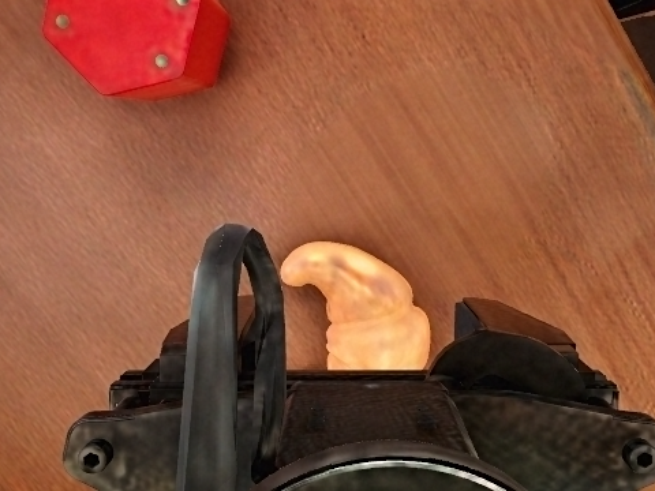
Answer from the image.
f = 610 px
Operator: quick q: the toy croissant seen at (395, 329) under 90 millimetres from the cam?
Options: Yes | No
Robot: No
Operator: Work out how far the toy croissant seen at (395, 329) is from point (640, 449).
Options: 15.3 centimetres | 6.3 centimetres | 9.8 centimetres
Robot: 9.8 centimetres
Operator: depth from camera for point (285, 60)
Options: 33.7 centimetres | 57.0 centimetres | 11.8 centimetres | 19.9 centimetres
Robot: 19.9 centimetres
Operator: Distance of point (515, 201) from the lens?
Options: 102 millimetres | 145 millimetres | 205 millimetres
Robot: 205 millimetres
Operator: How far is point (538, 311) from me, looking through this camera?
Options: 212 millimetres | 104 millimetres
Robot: 212 millimetres
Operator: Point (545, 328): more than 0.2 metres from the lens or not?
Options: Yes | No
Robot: No
